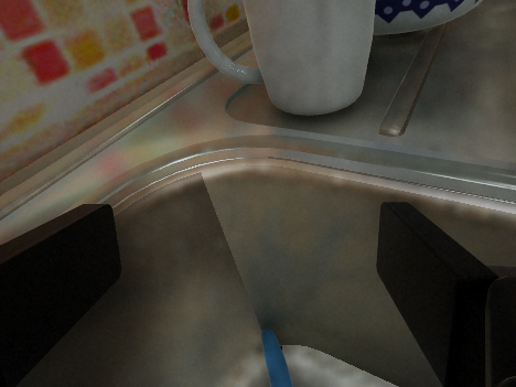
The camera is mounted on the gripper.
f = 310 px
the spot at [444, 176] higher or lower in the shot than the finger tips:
higher
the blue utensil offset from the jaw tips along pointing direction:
7 centimeters
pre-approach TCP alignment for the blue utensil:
right: 1 centimeter; down: 12 centimeters
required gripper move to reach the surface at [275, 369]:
right: 1 centimeter; down: 12 centimeters; forward: 7 centimeters
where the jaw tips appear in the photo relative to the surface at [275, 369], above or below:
above
